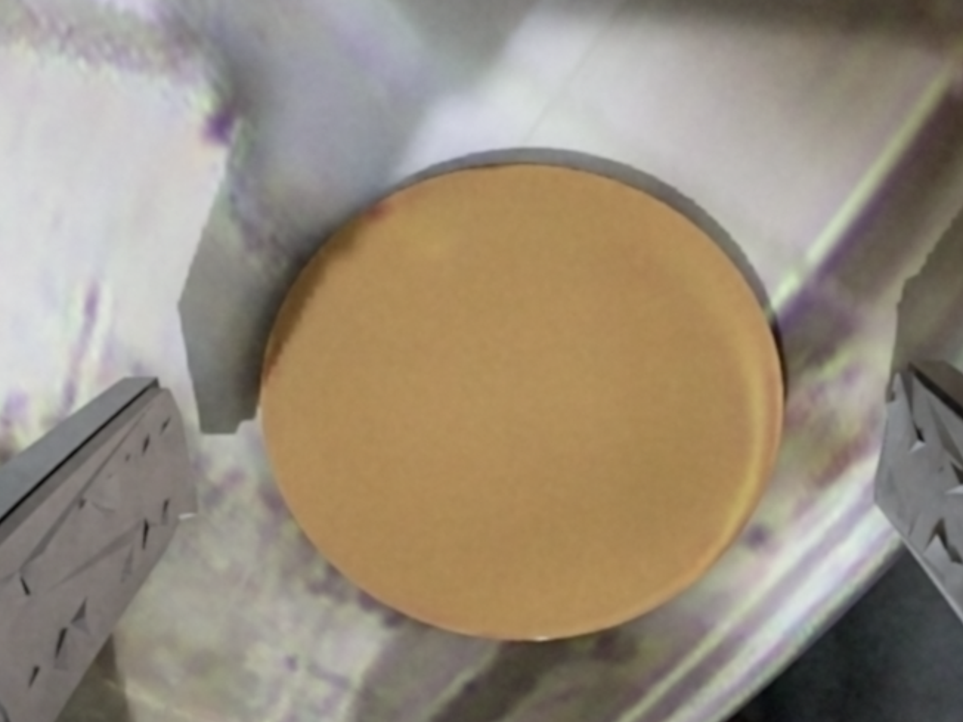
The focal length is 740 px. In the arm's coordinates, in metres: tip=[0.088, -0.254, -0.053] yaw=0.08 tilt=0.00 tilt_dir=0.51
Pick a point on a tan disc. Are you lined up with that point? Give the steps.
Tan disc: pixel (557, 325)
Where the gripper would land: (531, 419)
Offset right in the picture ~ 0.003 m
Offset up in the picture ~ 0.011 m
Picture right, in the arm's axes = (cos(yaw), sin(yaw)) = (cos(0.08), sin(0.08)) = (0.997, 0.080)
Picture up, in the arm's axes = (-sin(yaw), cos(yaw)) = (-0.080, 0.997)
Move = offset right * picture right + offset up * picture up = 0.003 * (0.997, 0.080) + 0.011 * (-0.080, 0.997) = (0.002, 0.011) m
Goal = tip + move = (0.088, -0.254) + (0.002, 0.011) = (0.090, -0.243) m
Distance to move = sqrt(0.002**2 + 0.011**2) = 0.011 m
Lined up (within 0.02 m)? 0.011 < 0.02, so yes
